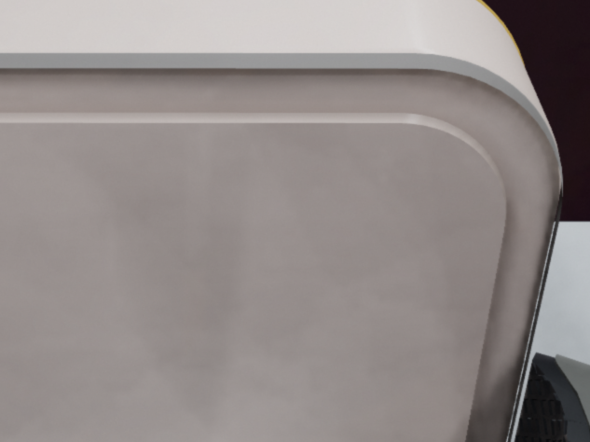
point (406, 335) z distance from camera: 0.11 metres
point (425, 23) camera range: 0.10 metres
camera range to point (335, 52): 0.10 metres
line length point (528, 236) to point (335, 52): 0.03 metres
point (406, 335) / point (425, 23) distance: 0.04 metres
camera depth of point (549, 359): 0.11 metres
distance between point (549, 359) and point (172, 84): 0.06 metres
